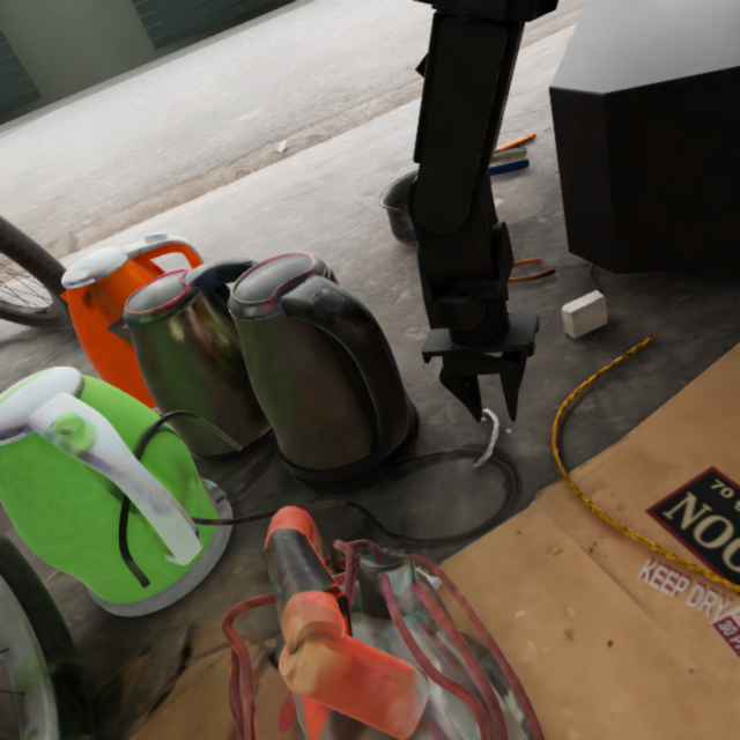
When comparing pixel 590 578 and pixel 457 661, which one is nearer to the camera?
pixel 457 661

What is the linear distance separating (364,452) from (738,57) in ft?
1.669

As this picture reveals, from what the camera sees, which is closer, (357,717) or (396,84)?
(357,717)

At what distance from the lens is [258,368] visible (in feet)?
1.818

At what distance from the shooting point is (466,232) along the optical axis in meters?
0.472

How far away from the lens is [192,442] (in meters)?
0.708

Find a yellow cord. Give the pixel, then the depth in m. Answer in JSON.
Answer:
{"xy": [628, 531], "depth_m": 0.478}

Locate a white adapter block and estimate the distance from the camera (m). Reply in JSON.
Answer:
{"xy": [586, 310], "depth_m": 0.680}

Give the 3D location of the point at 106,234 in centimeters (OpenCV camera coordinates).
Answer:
(-85.8, -44.3, 191.0)

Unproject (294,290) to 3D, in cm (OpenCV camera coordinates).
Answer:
(-6.7, -7.0, 51.6)

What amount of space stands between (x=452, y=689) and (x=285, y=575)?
0.121 metres

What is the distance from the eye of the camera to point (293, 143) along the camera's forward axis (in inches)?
79.69

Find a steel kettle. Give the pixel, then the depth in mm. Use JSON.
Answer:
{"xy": [305, 362], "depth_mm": 536}

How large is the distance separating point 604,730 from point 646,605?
96 mm

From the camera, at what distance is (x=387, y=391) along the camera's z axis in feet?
1.641

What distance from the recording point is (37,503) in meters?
0.488

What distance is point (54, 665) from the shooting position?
0.508 metres

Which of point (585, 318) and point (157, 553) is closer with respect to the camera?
point (157, 553)

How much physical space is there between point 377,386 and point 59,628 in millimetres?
370

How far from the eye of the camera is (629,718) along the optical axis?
1.269 ft
